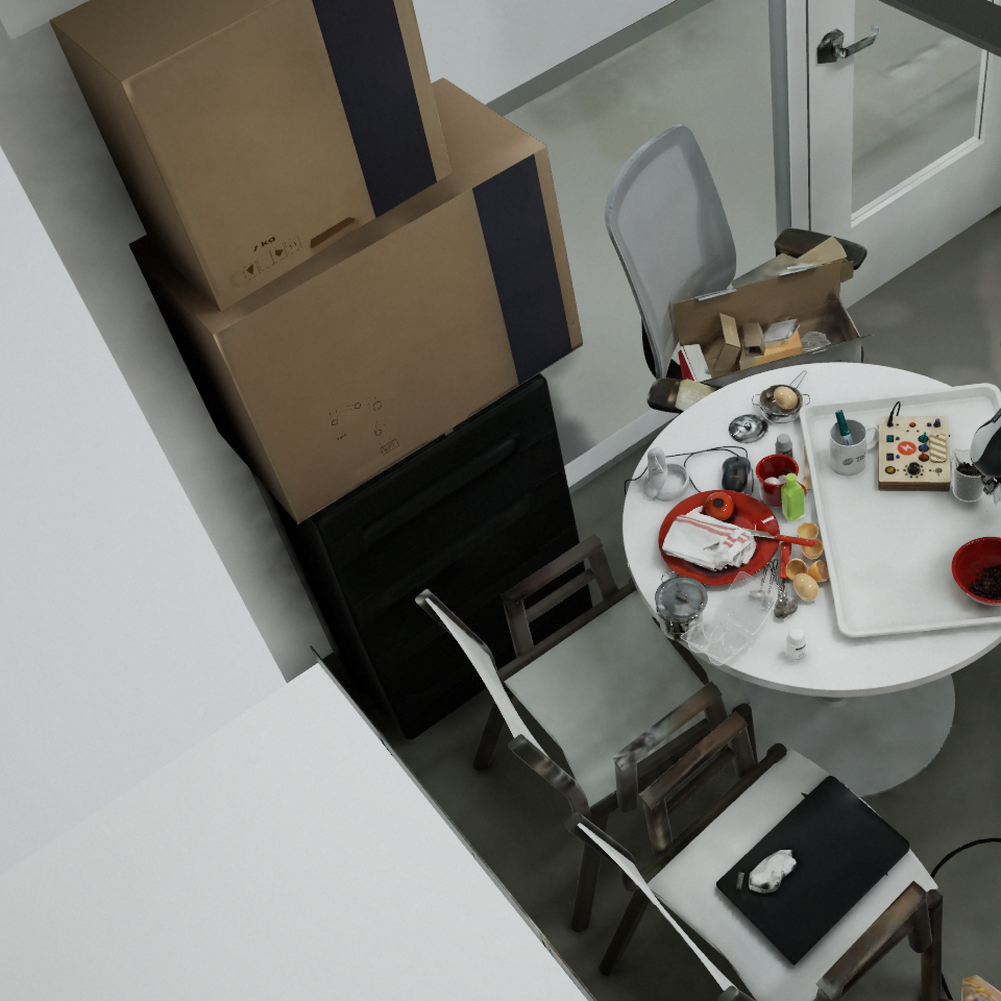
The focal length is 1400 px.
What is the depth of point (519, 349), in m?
3.02
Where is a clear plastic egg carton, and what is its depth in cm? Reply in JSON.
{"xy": [736, 612], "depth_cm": 285.3}
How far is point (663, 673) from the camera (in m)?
3.20
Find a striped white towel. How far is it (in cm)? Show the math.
Location: (730, 542)
Opposite edges: (669, 529), (740, 554)
Size in the image = sqrt((740 - 669)^2 + (554 - 529)^2) = 75 px
Actual size: about 15.9 cm
Depth = focal length * actual size / size in the image = 1400 * 15.9 / 75 = 296.8 cm
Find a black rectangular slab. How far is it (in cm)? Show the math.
Location: (827, 829)
Opposite edges: (753, 925), (870, 808)
Size in the image = sqrt((870 - 753)^2 + (925 - 808)^2) = 165 px
Actual size: about 33.8 cm
Depth = focal length * actual size / size in the image = 1400 * 33.8 / 165 = 286.8 cm
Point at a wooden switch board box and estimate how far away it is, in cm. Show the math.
Location: (910, 460)
Opposite edges: (878, 454), (949, 454)
Size in the image = 949 - 878 = 71 px
Actual size: about 15.1 cm
Depth = focal length * actual size / size in the image = 1400 * 15.1 / 71 = 297.7 cm
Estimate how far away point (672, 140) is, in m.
3.42
